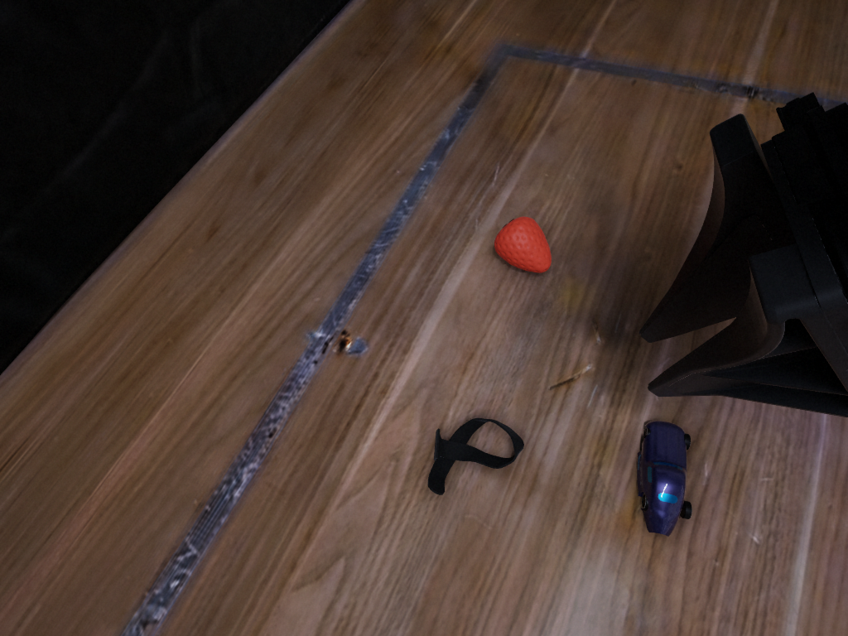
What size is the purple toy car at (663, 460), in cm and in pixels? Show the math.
Actual size ≈ 7.3 cm
Opposite edges: (662, 420), (665, 534)
Size in pixels = √((665 - 662)² + (534 - 420)²) = 114 px
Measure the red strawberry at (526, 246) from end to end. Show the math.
Actual size ≈ 5.2 cm
Opposite edges: (504, 225), (548, 268)
Size in pixels = √((548 - 504)² + (268 - 225)²) = 62 px
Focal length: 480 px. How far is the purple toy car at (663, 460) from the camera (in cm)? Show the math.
Distance = focal length · actual size / size in pixels = 480 · 7.3 / 114 = 30.7 cm
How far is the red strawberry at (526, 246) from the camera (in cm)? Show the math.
Distance = focal length · actual size / size in pixels = 480 · 5.2 / 62 = 40.3 cm
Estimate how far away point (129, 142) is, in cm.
47.9
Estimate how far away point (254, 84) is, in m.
0.610
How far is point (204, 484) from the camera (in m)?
0.361
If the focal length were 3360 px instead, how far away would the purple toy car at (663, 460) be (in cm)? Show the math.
Distance = focal length · actual size / size in pixels = 3360 · 7.3 / 114 = 215.2 cm
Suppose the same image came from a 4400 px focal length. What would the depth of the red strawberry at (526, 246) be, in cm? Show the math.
Distance = focal length · actual size / size in pixels = 4400 · 5.2 / 62 = 369.0 cm
